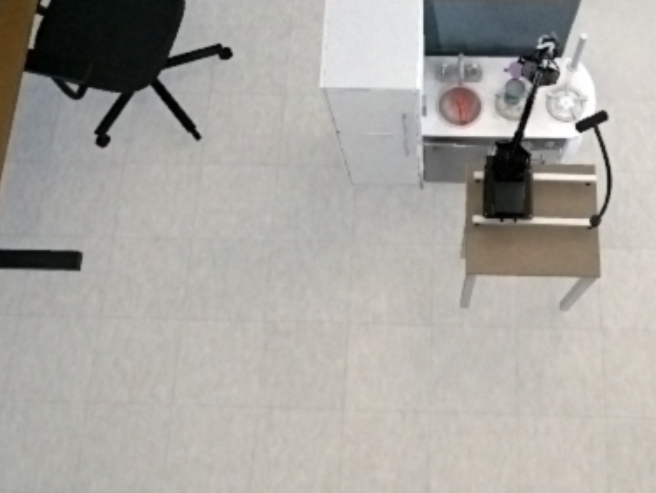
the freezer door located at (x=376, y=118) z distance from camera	239cm
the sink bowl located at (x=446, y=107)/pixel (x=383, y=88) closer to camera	pixel (x=383, y=88)
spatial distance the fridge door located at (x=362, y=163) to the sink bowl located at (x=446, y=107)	38cm
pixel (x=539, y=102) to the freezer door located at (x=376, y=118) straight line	57cm
